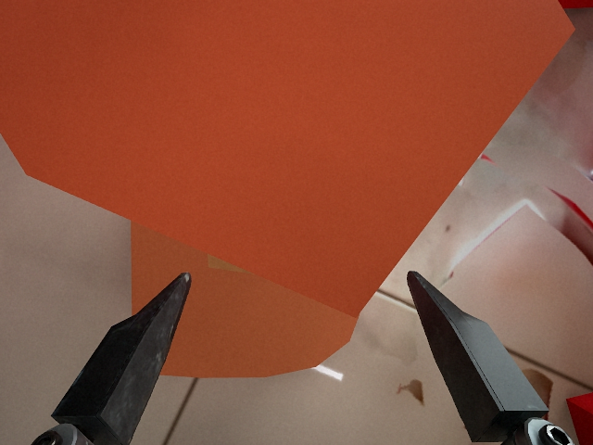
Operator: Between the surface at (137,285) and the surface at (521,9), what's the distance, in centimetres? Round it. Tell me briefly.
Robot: approx 29 centimeters
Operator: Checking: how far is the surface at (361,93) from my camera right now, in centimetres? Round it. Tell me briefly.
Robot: Roughly 13 centimeters from the viewpoint.
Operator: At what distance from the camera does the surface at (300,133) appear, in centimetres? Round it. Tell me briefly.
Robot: Close to 12 centimeters.
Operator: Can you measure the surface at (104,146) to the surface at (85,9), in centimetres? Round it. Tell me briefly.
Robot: Looks like 7 centimeters.
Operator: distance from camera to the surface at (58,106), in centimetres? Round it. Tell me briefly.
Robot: 12 centimeters, roughly.
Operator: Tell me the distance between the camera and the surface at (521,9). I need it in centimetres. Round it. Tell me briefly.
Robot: Estimated at 13 centimeters.
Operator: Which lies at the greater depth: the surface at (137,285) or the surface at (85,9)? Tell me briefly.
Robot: My answer is the surface at (137,285).
